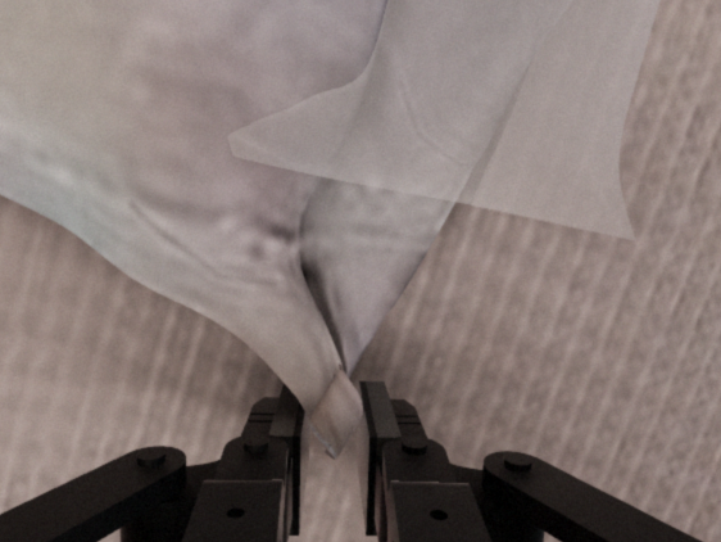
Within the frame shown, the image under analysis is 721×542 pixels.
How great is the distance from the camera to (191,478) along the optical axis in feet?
0.354

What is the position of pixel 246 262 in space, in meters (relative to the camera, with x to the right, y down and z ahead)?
(-0.025, -0.002, 0.125)

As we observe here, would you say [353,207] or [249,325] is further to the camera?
[353,207]

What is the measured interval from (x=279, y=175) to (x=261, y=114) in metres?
0.016

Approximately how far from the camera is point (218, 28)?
106 millimetres

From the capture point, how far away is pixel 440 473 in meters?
0.103

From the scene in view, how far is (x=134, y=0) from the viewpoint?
10.4 centimetres

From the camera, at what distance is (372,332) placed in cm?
16.6

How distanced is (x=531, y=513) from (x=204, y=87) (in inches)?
3.73

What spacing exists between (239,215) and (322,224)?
0.105ft

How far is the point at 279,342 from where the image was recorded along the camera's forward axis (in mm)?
126

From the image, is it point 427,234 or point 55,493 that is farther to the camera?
point 427,234

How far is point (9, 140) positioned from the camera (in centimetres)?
13.6

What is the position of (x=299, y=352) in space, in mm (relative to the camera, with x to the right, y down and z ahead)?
(-14, 18, 129)

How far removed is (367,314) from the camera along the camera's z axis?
6.38 inches

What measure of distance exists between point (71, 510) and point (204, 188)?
0.062 metres
